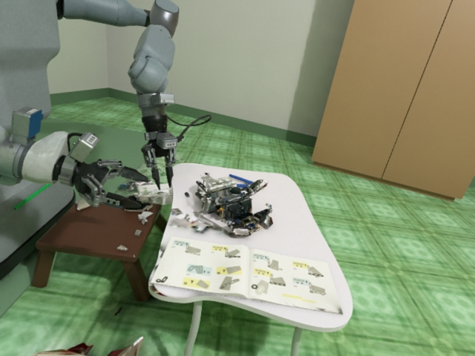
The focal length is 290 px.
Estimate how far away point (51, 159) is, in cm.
50.5
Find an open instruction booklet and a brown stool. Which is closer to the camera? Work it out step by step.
Open instruction booklet: pixel (299, 291), depth ≈ 56.1 cm
Brown stool: pixel (87, 222), depth ≈ 81.9 cm
Comparison: 56.1 < 81.9
Closer: open instruction booklet
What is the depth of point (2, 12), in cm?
57.7
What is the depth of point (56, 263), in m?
0.88
